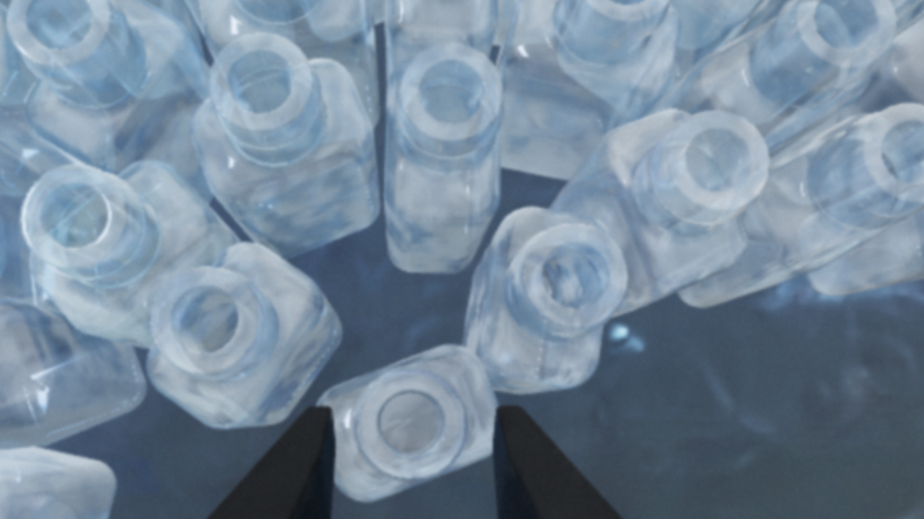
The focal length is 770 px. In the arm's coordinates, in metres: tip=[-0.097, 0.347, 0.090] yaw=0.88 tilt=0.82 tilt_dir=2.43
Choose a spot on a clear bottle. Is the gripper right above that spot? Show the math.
Clear bottle: pixel (214, 328)
Where the gripper would land: (408, 416)
Error right in the picture ≈ -0.046 m
Error up in the picture ≈ 0.021 m
Picture right, in the arm's axes = (cos(yaw), sin(yaw)) = (cos(0.88), sin(0.88)) = (0.637, 0.771)
Picture up, in the arm's axes = (-sin(yaw), cos(yaw)) = (-0.771, 0.637)
Move = error right · picture right + error up · picture up = -0.046 · (0.637, 0.771) + 0.021 · (-0.771, 0.637) = (-0.045, -0.022) m
Goal = tip + move = (-0.097, 0.347) + (-0.045, -0.022) = (-0.142, 0.325) m
Length of the move = √((-0.045)² + (-0.022)²) = 0.050 m
Lined up (within 0.02 m)? 0.050 ≥ 0.02, so no
